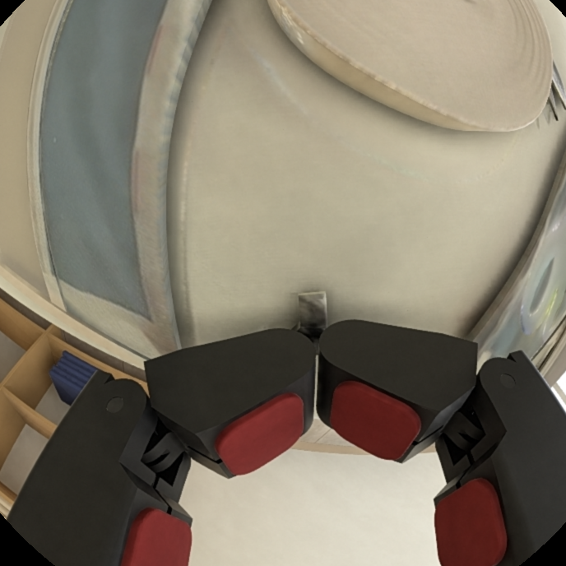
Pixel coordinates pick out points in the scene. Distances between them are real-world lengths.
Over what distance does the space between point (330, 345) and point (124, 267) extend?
3.27 inches

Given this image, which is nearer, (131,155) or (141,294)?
(131,155)

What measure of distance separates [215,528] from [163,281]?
1.588 m

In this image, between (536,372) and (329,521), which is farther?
(329,521)

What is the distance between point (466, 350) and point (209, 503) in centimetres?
161.8

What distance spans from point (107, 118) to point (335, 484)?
6.529ft

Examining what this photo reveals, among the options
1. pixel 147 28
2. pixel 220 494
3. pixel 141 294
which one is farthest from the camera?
pixel 220 494

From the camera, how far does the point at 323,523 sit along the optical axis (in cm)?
110.2

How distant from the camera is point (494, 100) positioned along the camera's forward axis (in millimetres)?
47

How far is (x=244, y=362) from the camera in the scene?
7.7 centimetres

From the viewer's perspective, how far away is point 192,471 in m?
1.170

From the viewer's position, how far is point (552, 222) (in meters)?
0.076

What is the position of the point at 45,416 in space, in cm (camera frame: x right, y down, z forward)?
(-141.8, 82.5, 94.0)

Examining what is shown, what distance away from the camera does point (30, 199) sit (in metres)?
0.075

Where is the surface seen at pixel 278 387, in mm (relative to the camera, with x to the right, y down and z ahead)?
(-1, 29, 68)

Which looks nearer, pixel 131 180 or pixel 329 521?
pixel 131 180

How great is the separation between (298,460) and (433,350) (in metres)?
1.842

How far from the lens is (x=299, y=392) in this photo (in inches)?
2.90

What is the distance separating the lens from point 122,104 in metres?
0.059

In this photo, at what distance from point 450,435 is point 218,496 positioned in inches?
63.39

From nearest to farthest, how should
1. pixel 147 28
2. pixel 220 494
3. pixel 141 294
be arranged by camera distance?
pixel 147 28 → pixel 141 294 → pixel 220 494

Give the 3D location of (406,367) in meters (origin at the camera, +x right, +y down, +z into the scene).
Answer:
(0.037, 0.026, 0.069)

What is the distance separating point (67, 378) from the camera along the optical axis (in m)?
0.946
